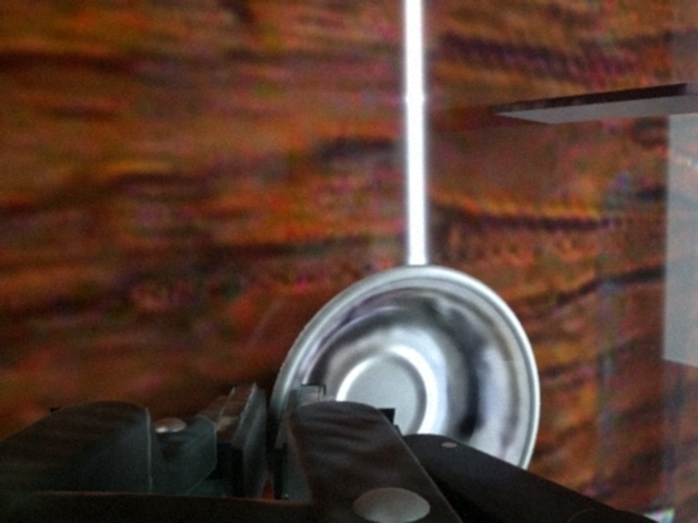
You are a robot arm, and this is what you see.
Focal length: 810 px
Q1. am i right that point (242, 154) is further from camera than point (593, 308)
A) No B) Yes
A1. A)

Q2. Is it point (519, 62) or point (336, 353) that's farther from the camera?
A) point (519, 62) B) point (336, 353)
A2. A)

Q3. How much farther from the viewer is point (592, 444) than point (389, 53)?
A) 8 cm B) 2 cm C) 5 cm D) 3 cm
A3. C)

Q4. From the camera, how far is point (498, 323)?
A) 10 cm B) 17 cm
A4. B)

